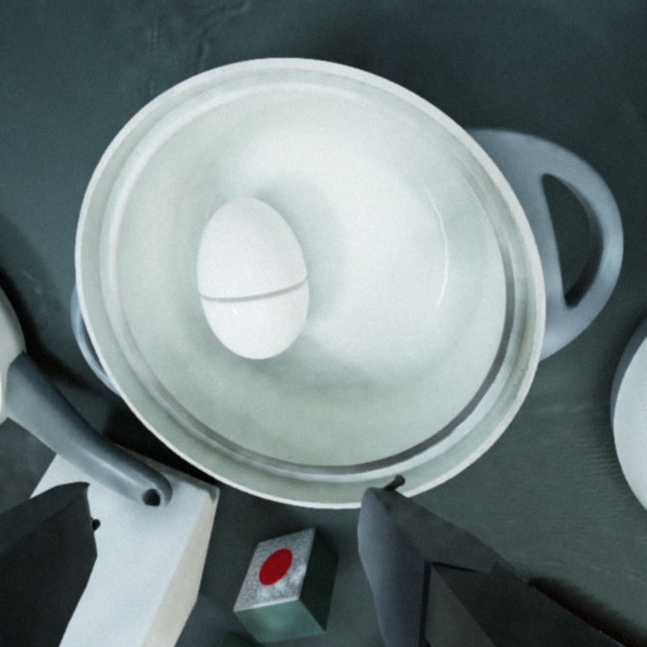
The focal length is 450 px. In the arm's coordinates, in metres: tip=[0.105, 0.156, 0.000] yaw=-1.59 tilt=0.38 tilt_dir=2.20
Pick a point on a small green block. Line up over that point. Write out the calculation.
Small green block: at (284, 607)
Where the gripper would land: (324, 317)
Gap right in the image ≈ -0.005 m
Gap up in the image ≈ -0.118 m
Image right, in the arm's axes = (cos(yaw), sin(yaw)) = (cos(-1.59), sin(-1.59)) = (-0.019, -1.000)
Image up, in the arm's axes = (-sin(yaw), cos(yaw)) = (1.000, -0.019)
Move = gap right × image right + gap up × image up = -0.005 × (-0.019, -1.000) + (-0.118) × (1.000, -0.019) = (-0.118, 0.007) m
New position = tip + move = (0.105, 0.156) + (-0.118, 0.007) = (-0.013, 0.163) m
Length of the move = √((-0.118)² + 0.007²) = 0.118 m
Already lined up (within 0.02 m)? 0.118 ≥ 0.02, so no
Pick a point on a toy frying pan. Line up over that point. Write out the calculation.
Toy frying pan: at (16, 387)
Where the gripper would land: (324, 317)
Gap right in the image ≈ -0.131 m
Gap up in the image ≈ -0.042 m
Image right, in the arm's axes = (cos(yaw), sin(yaw)) = (cos(-1.59), sin(-1.59)) = (-0.019, -1.000)
Image up, in the arm's axes = (-sin(yaw), cos(yaw)) = (1.000, -0.019)
Move = gap right × image right + gap up × image up = -0.131 × (-0.019, -1.000) + (-0.042) × (1.000, -0.019) = (-0.040, 0.132) m
New position = tip + move = (0.105, 0.156) + (-0.040, 0.132) = (0.065, 0.288) m
Length of the move = √((-0.040)² + 0.132²) = 0.138 m
Already lined up (within 0.02 m)? 0.138 ≥ 0.02, so no
